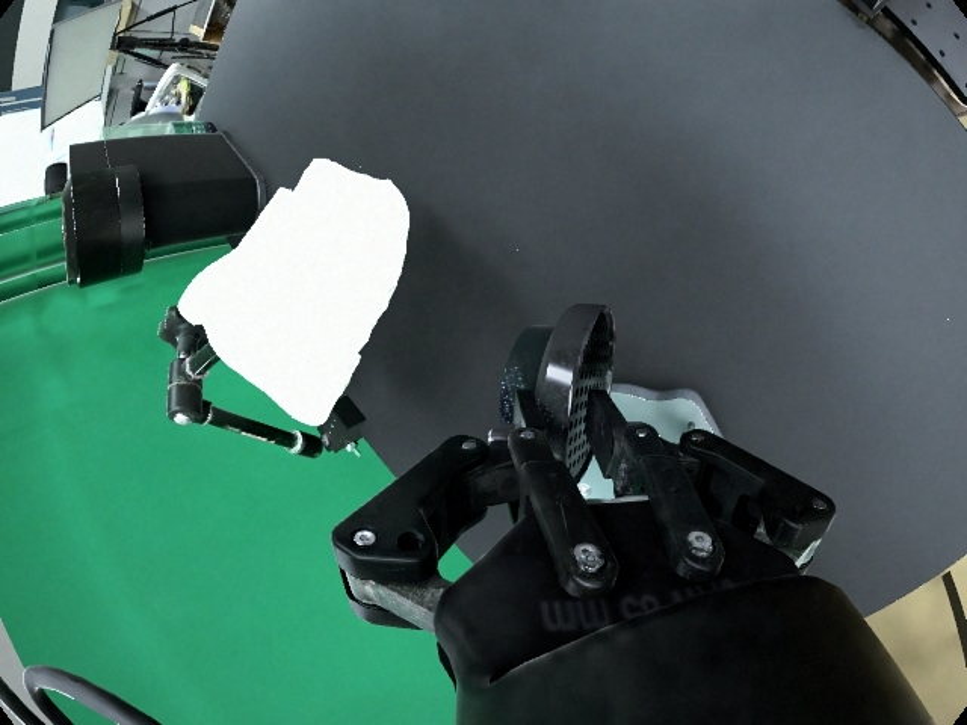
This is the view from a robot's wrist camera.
Prompt: How far ahead along the tool axis is the white cloth @ (308, 322) from the TCP (meters)? Just the number.
Response: 0.062

Prompt: Am I supposed to move up or down in my camera frame to point at the white cloth @ (308, 322)?
Response: up

Prompt: Need the left-right offset of the white cloth @ (308, 322) wrt the fingertips. Give it in meters. Just the number. Use signs: + is right.
Response: -0.134

